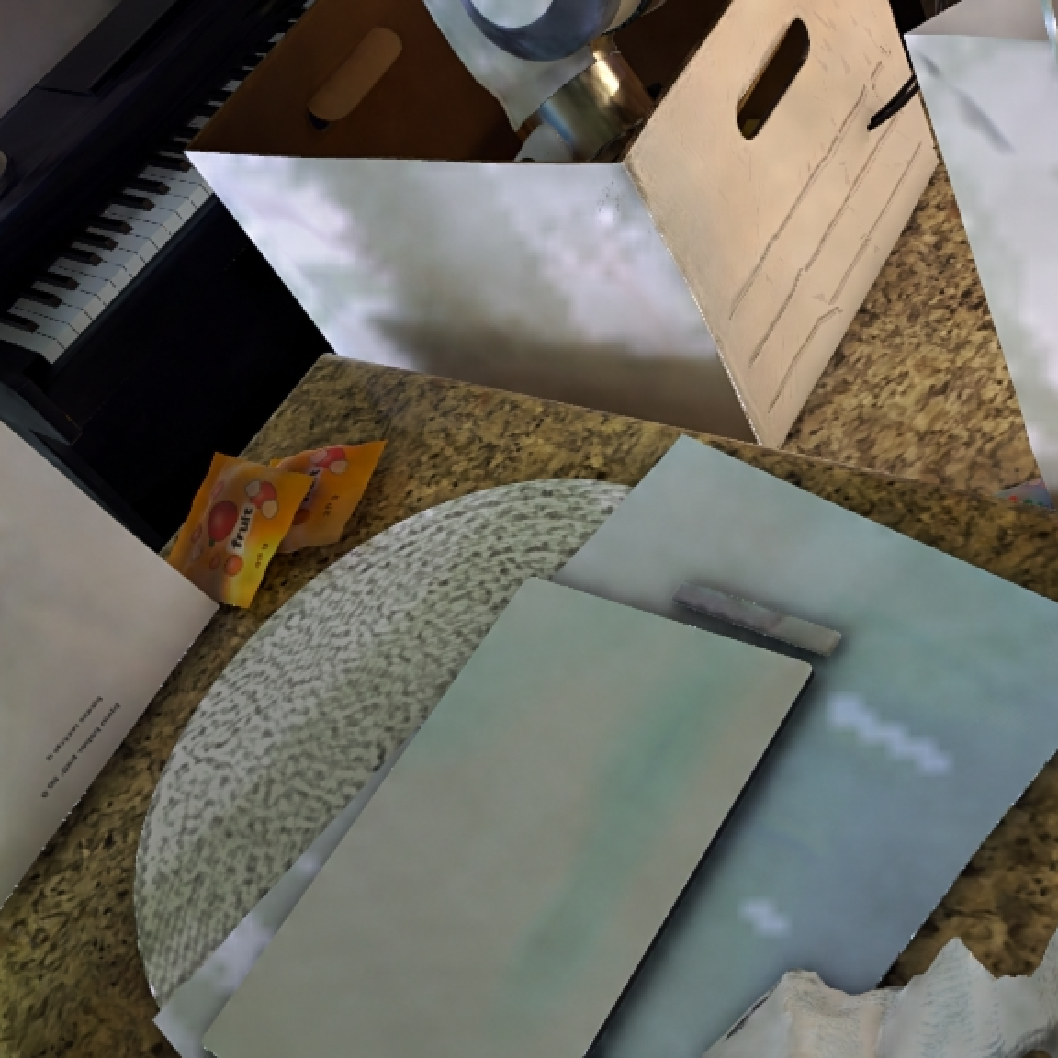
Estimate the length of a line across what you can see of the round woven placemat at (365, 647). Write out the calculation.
Real size ≈ 32.3 cm
Edges: (134, 904), (515, 483)
Size in the image = √((515 − 134)² + (904 − 483)²) = 568 px
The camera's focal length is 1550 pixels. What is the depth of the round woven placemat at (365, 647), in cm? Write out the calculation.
Distance = focal length × real size ÷ size in the image = 1550 × 32.3 ÷ 568 = 88.1 cm
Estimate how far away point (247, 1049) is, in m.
0.752
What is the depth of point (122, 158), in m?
1.961
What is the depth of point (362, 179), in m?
1.006
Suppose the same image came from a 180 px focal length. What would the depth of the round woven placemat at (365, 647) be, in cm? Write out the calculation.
Distance = focal length × real size ÷ size in the image = 180 × 32.3 ÷ 568 = 10.2 cm
